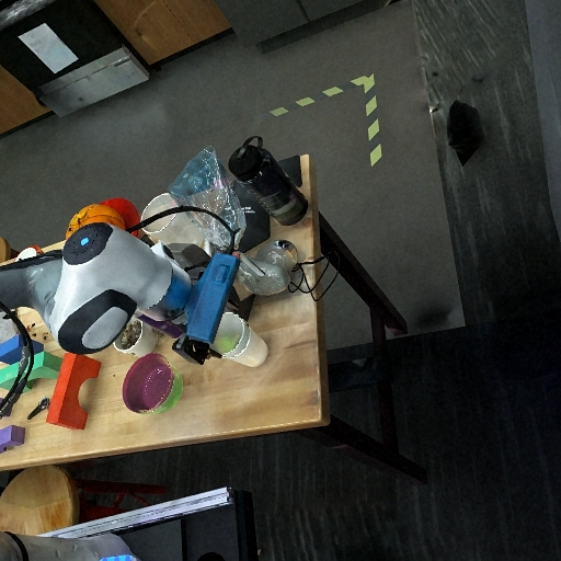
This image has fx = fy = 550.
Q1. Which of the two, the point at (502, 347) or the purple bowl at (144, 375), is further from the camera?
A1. the point at (502, 347)

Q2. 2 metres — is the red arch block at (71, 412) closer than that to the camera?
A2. yes

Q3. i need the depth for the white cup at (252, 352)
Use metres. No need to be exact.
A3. 0.99 metres

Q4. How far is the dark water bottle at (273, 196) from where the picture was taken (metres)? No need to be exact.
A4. 1.06 metres

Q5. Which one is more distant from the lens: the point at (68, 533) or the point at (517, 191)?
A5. the point at (517, 191)

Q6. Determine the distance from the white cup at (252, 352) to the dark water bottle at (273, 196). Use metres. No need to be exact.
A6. 0.30 metres

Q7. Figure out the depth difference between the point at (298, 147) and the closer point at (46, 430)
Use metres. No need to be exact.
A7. 1.45 metres

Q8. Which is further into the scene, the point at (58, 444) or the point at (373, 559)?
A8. the point at (373, 559)

